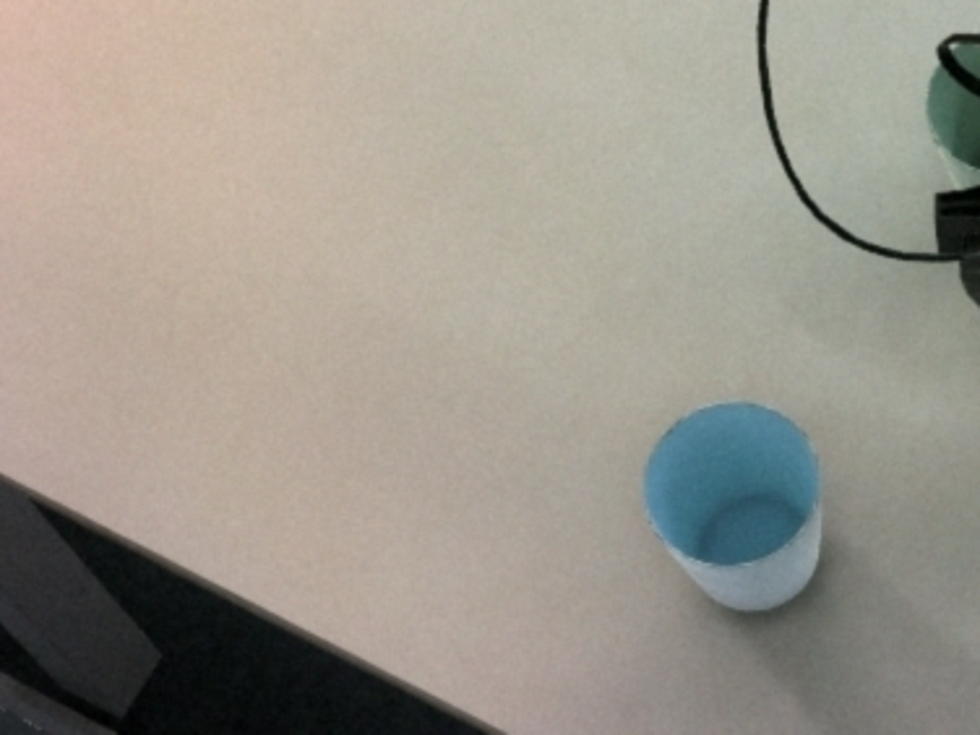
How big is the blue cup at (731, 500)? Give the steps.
Physical span ≈ 9.3 cm
Opposite edges: (731, 401), (731, 607)
Span in the image = 607 - 401 = 206 px
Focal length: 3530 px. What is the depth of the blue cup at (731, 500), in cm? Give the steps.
Distance = focal length · physical span / span in the image = 3530 · 9.3 / 206 = 159.4 cm
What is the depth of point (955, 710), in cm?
151.6
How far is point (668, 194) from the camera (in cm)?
163.9
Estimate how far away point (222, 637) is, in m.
2.36
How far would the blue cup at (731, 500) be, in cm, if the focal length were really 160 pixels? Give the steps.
Distance = focal length · physical span / span in the image = 160 · 9.3 / 206 = 7.2 cm
